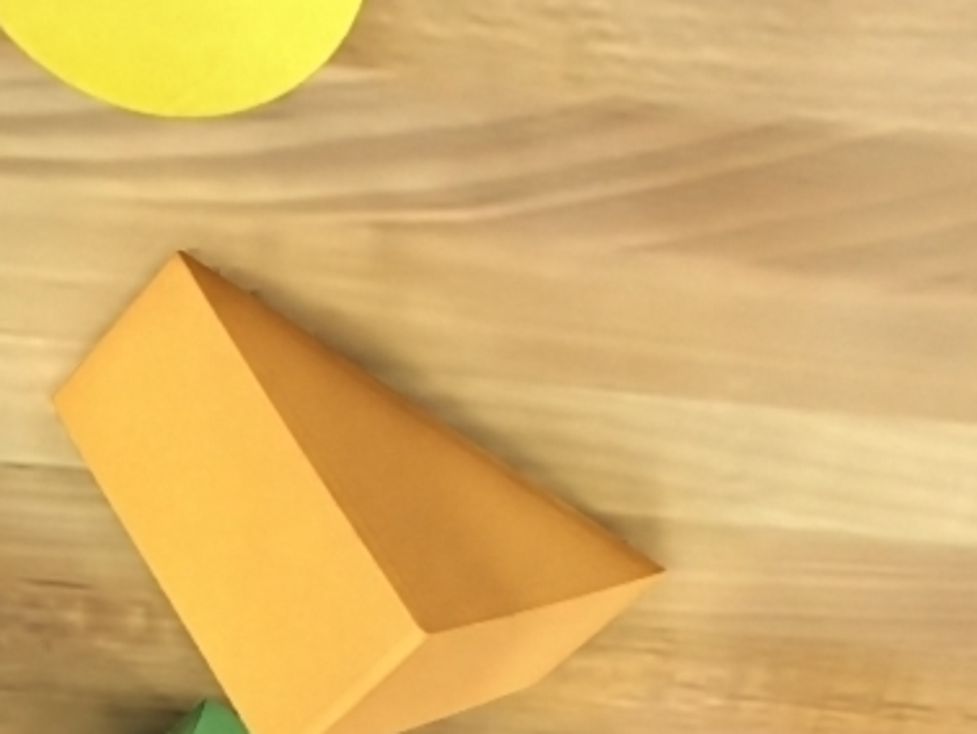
[request] Along the viewing direction, how far away is the orange triangular block at (326,489)?
[reply] 0.242 m
[request] Please, the length of the orange triangular block at (326,489)?
[reply] 0.092 m
[request] How broad is the orange triangular block at (326,489)?
[reply] 0.054 m
